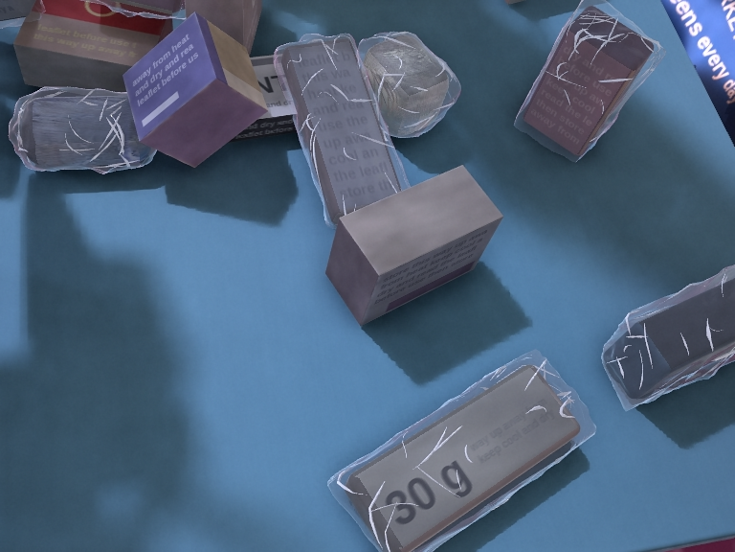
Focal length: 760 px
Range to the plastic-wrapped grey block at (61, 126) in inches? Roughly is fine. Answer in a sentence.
Looking through the camera, the plastic-wrapped grey block at (61, 126) is about 11 inches away.
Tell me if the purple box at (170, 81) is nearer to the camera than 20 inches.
yes
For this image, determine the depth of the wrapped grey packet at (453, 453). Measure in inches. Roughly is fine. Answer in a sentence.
From the lens, the wrapped grey packet at (453, 453) is about 10 inches away.
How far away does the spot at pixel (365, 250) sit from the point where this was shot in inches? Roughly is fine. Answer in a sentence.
In camera coordinates, the spot at pixel (365, 250) has a depth of 11 inches.
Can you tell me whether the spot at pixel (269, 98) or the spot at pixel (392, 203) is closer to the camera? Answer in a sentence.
In the depth comparison of the spot at pixel (269, 98) and the spot at pixel (392, 203), the closer one is the spot at pixel (392, 203).
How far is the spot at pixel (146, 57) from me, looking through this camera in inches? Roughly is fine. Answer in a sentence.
The estimated depth of the spot at pixel (146, 57) from the camera is 12 inches.
